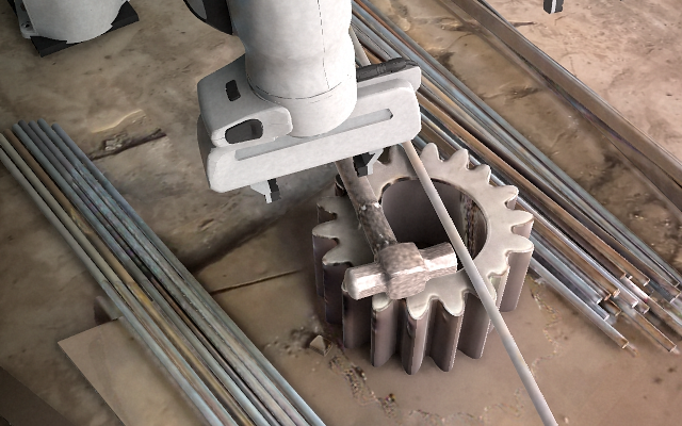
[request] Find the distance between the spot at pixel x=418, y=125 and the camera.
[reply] 71.1 centimeters
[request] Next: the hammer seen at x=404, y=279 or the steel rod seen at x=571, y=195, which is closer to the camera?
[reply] the hammer
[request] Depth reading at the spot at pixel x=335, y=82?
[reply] 60.4 centimeters
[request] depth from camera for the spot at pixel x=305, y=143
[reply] 68.4 centimeters
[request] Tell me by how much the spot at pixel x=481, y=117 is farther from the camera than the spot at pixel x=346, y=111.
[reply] 50.3 centimeters
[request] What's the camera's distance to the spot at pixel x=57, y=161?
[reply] 109.5 centimeters
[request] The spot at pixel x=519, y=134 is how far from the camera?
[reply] 112.5 centimeters
